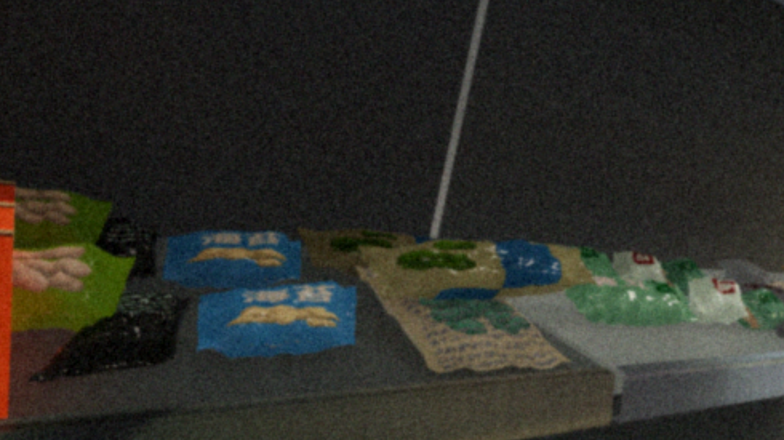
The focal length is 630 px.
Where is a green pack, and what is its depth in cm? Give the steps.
Pixel: (672, 303)
Endpoints: (632, 276), (632, 326)
Size in the image = 326 - 276 = 50 px
True size ≈ 5.6 cm
Depth = focal length × true size / size in the image = 630 × 5.6 / 50 = 70.6 cm
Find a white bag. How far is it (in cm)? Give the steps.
Pixel: (706, 303)
Endpoints: (717, 280), (720, 323)
Size in the image = √((720 - 717)² + (323 - 280)²) = 43 px
True size ≈ 5.3 cm
Depth = focal length × true size / size in the image = 630 × 5.3 / 43 = 77.7 cm
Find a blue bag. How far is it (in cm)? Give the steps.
Pixel: (260, 324)
Endpoints: (196, 327), (354, 314)
Size in the image = √((354 - 196)² + (327 - 314)²) = 159 px
True size ≈ 11.3 cm
Depth = focal length × true size / size in the image = 630 × 11.3 / 159 = 44.8 cm
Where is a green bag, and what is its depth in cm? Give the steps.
Pixel: (37, 290)
Endpoints: (73, 243), (73, 330)
Size in the image = 330 - 243 = 87 px
True size ≈ 5.1 cm
Depth = focal length × true size / size in the image = 630 × 5.1 / 87 = 36.9 cm
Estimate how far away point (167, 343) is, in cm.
39.5
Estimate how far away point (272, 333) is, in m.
0.423
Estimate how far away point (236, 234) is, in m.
0.540
